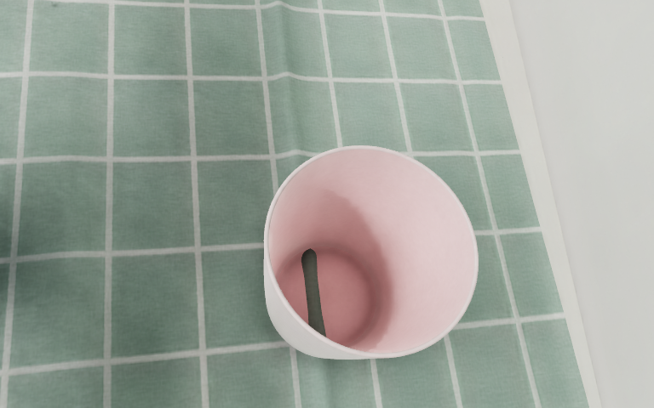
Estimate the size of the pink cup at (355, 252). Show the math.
Real size ≈ 8.0 cm
Endpoints: (263, 252), (477, 252)
Size in the image = 477 - 263 = 214 px
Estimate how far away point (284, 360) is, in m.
0.253
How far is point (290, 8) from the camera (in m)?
0.326
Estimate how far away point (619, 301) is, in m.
0.270
